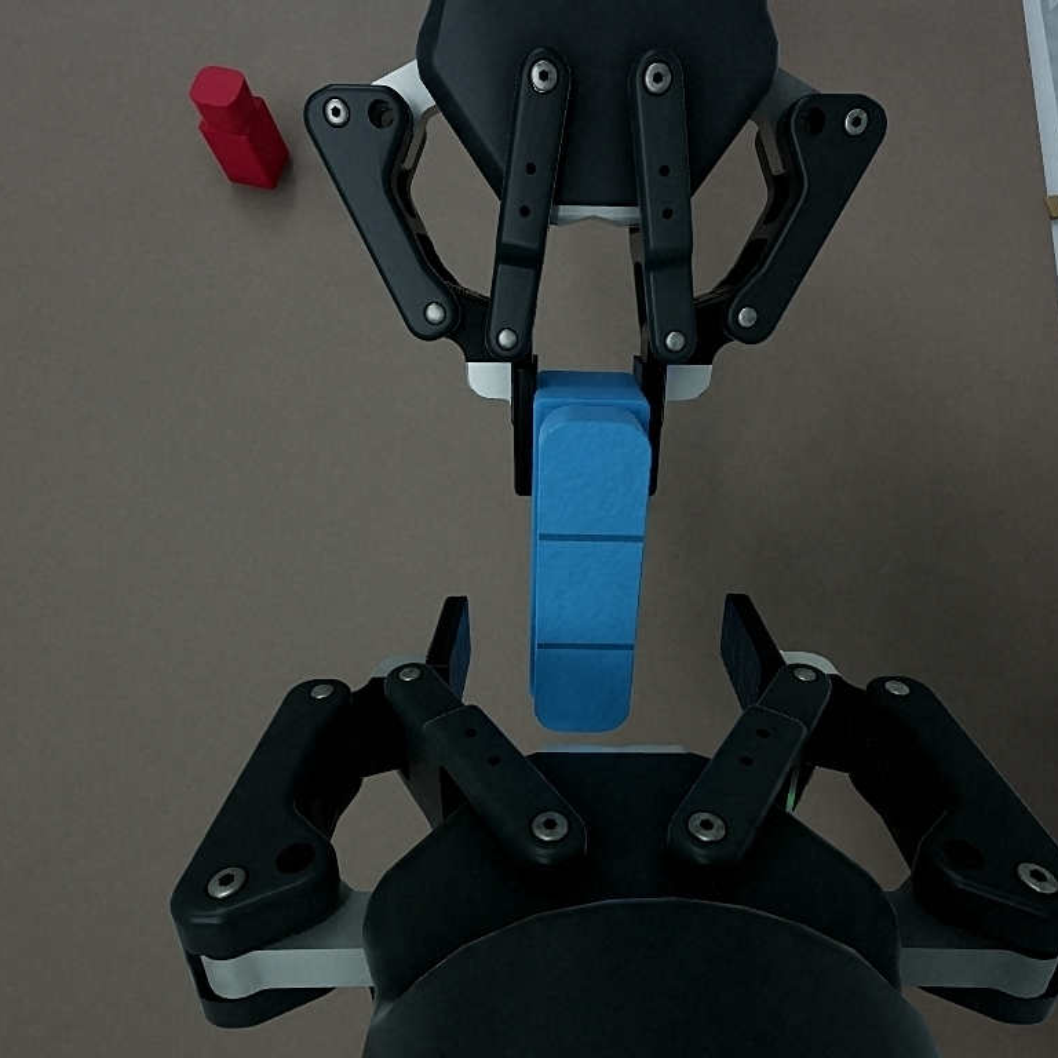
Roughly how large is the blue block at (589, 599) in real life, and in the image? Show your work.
Real size ≈ 10.1 cm
Opposite edges: (587, 732), (593, 372)
Size in pixels = √((593 - 587)² + (732 - 372)²) = 360 px
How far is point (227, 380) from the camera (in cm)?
37.1
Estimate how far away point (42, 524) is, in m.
0.348
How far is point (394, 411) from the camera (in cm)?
36.7
